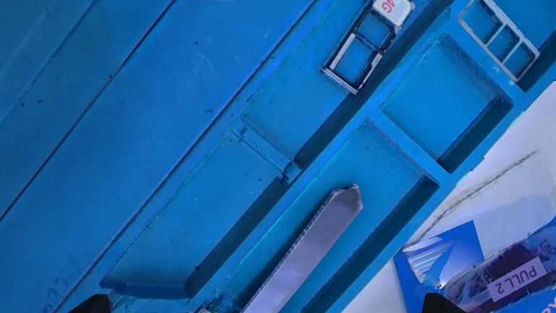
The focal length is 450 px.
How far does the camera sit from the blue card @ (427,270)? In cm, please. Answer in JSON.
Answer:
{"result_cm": 19.4}
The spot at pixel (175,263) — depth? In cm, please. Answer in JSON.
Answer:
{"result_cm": 17.6}
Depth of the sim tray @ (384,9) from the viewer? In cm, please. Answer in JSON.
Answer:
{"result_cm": 16.0}
